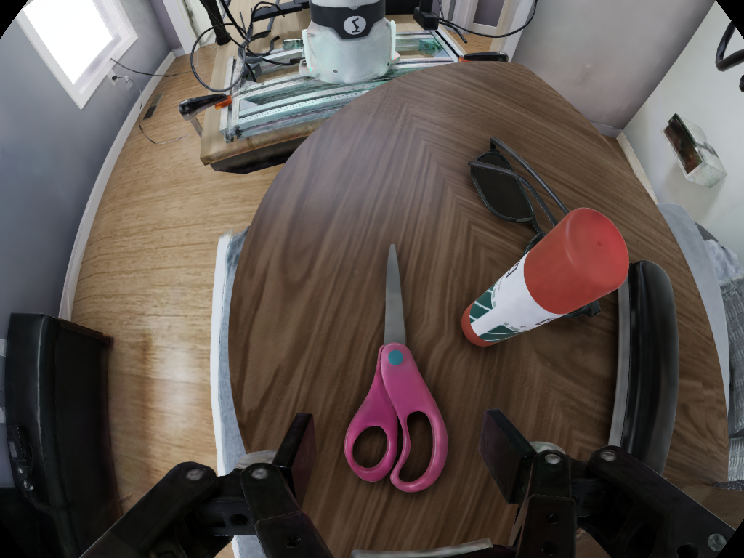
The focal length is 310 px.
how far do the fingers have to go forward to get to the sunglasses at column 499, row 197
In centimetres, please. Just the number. 8.2
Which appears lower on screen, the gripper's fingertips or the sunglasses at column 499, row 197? the gripper's fingertips
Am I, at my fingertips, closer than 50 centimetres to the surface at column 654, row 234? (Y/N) Y
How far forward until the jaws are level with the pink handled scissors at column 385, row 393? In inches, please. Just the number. 1.1
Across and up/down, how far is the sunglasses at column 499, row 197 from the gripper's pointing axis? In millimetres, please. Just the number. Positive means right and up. 78, 117
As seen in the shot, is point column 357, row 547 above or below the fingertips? below
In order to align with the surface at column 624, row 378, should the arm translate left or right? right
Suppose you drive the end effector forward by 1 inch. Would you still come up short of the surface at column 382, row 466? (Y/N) N
